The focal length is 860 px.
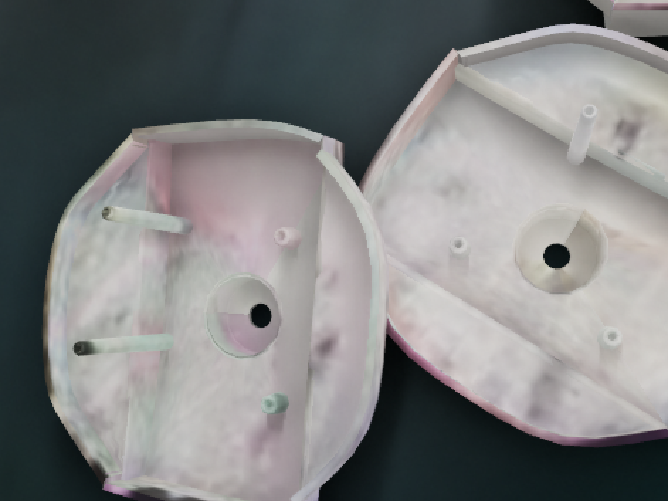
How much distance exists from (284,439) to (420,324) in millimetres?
53

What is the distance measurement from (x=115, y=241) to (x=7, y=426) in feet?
0.257

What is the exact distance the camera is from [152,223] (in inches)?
9.68

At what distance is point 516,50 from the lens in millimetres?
240

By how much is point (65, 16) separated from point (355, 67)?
10.6 centimetres

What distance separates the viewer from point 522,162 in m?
0.250

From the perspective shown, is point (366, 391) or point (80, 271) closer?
point (366, 391)

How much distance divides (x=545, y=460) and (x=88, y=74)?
196 millimetres

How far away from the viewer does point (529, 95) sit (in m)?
0.240

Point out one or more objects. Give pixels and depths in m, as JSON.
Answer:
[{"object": "white housing", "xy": [185, 239], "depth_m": 0.267}]

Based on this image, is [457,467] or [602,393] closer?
[602,393]

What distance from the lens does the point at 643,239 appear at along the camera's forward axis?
24.1 cm

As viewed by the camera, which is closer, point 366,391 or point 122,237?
point 366,391

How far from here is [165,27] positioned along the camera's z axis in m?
0.294

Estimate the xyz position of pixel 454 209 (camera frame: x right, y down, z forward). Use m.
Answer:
(0.035, -0.012, 0.251)

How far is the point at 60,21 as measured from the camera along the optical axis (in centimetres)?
30.3

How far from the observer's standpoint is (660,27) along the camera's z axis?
0.239 m

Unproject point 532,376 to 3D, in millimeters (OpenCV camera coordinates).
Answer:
(53, 34, 230)
